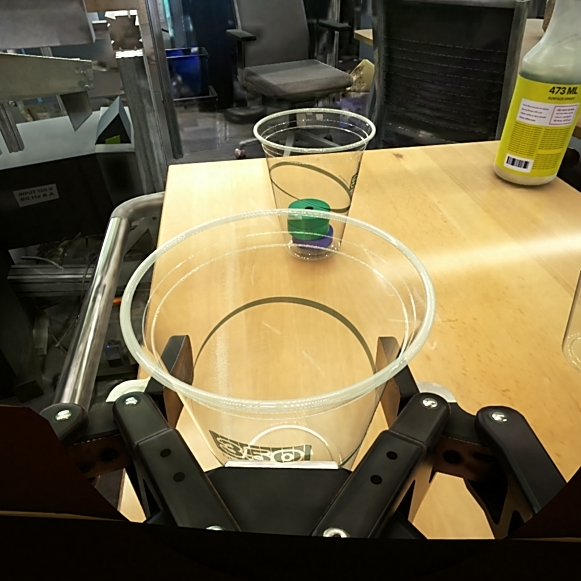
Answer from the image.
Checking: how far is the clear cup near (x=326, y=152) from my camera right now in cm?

about 30.9cm

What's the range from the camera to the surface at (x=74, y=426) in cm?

about 12.6cm

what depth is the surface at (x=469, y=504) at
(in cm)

about 22.4cm

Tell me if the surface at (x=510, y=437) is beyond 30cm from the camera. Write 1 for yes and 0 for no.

0

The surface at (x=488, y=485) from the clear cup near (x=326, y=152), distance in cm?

about 23.7cm

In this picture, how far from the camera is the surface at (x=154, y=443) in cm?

about 11.3cm

